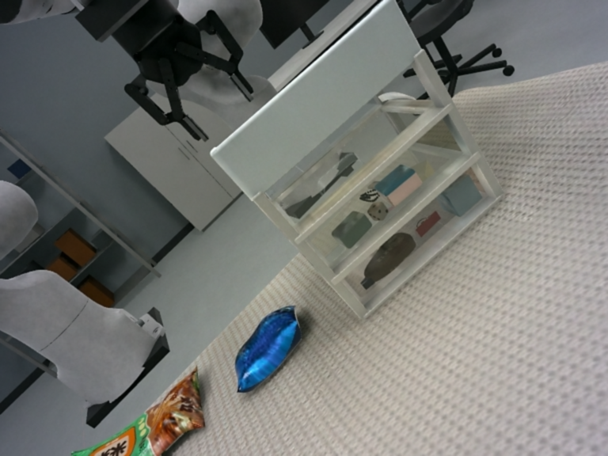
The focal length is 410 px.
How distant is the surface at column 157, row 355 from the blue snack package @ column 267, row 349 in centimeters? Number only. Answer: 31.8
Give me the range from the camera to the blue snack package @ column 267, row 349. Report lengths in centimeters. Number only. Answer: 47.9
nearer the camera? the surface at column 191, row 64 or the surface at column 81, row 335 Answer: surface at column 191, row 64
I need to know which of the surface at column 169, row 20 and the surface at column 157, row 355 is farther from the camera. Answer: surface at column 157, row 355
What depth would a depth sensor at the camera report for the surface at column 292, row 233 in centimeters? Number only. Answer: 39.5
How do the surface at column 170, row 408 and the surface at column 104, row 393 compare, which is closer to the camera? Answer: surface at column 170, row 408
